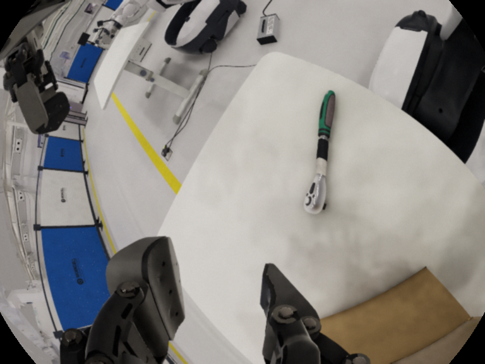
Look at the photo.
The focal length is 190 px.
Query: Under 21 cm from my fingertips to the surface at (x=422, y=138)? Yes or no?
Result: No
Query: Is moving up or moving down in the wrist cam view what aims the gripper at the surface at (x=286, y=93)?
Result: Up
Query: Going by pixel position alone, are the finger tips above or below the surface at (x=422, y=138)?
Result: Below
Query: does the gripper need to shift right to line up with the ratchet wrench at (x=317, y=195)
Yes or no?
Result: Yes
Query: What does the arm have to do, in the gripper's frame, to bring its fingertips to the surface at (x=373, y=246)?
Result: Right: 21.3 cm / down: 6.9 cm / forward: 11.4 cm
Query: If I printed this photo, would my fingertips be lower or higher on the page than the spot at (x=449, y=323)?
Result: Higher
